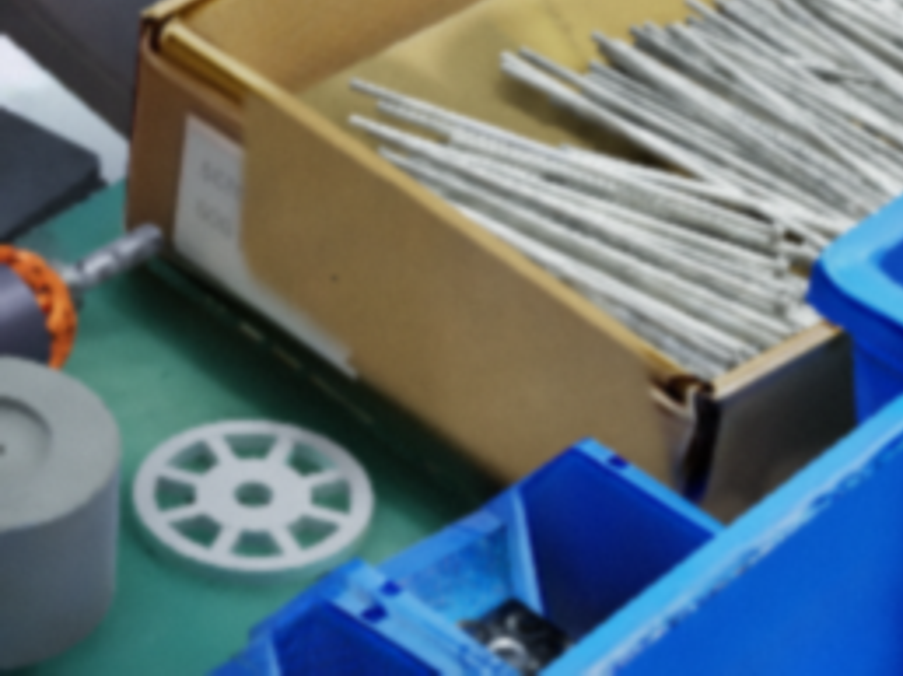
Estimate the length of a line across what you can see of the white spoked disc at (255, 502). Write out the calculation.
Actual size ≈ 7.3 cm
Opposite edges: (133, 502), (370, 502)
Size in the image = 370 − 133 = 237 px
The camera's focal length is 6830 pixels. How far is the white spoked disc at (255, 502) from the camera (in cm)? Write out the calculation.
Depth = focal length × actual size ÷ size in the image = 6830 × 7.3 ÷ 237 = 210.4 cm
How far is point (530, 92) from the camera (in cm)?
223.6
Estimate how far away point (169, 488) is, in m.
2.129
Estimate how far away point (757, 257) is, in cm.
218.1
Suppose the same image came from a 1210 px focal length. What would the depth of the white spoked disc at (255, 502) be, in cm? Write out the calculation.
Depth = focal length × actual size ÷ size in the image = 1210 × 7.3 ÷ 237 = 37.3 cm
